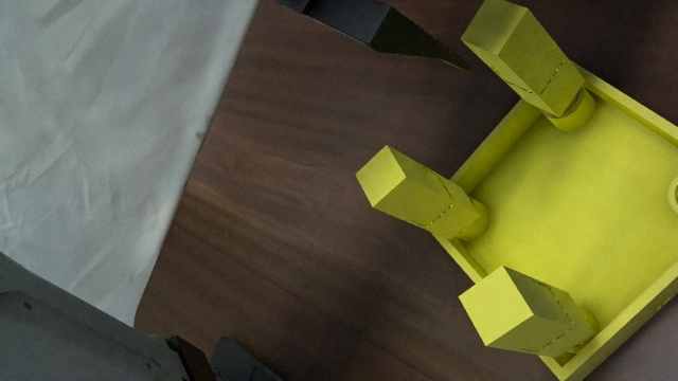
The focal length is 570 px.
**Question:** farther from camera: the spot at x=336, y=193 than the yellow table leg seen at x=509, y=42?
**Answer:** yes

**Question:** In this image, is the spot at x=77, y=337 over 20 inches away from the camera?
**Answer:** no

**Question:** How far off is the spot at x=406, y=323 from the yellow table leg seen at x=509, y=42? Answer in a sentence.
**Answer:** The straight-line distance between the yellow table leg seen at x=509, y=42 and the spot at x=406, y=323 is 9.8 inches.

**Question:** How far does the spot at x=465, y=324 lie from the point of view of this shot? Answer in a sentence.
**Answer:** From where the picture was taken, the spot at x=465, y=324 is about 17.2 inches away.

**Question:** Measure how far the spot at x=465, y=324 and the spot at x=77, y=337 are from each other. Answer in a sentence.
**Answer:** The Euclidean distance from the spot at x=465, y=324 to the spot at x=77, y=337 measures 10.7 inches.

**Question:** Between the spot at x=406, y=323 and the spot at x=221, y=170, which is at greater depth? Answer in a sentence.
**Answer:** In terms of distance to the camera, between the spot at x=406, y=323 and the spot at x=221, y=170 the larger belongs to the spot at x=221, y=170.

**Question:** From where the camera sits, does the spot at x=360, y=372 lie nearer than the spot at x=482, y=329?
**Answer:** no

